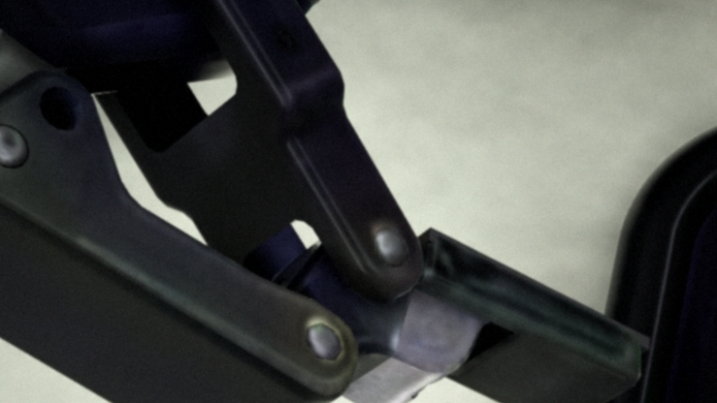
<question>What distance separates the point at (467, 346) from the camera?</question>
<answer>Its depth is about 40 cm.</answer>
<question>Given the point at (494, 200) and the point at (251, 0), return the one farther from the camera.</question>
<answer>I'd go with the point at (494, 200).</answer>
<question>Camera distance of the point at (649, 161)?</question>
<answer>60 cm or so.</answer>
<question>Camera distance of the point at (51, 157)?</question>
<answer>Somewhere near 37 cm.</answer>
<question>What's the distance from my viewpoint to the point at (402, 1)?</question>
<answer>Roughly 62 cm from the viewpoint.</answer>
